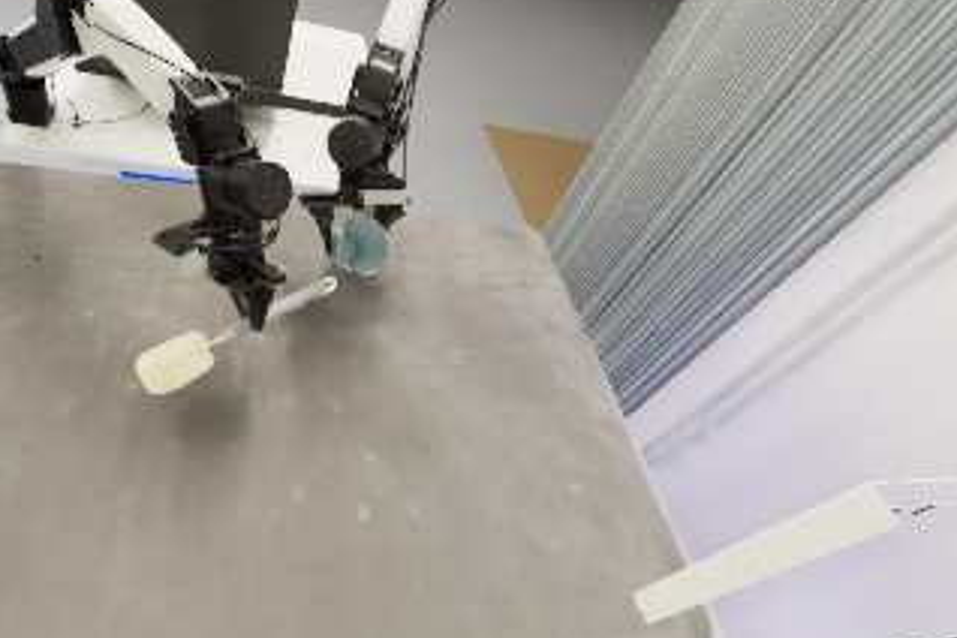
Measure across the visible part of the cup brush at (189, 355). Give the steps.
Real size ≈ 13.6 cm
Edge pixels: (141, 379), (250, 325)
Size in pixels = √((250 − 141)² + (379 − 325)²) = 122 px
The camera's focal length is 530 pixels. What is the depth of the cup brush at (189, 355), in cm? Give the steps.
Distance from the camera = focal length × real size ÷ size in pixels = 530 × 13.6 ÷ 122 = 59.1 cm
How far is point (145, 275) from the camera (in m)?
0.765
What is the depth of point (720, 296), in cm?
143.2
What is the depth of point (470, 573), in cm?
60.8
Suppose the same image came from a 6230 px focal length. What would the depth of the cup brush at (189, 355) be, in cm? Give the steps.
Distance from the camera = focal length × real size ÷ size in pixels = 6230 × 13.6 ÷ 122 = 694.5 cm
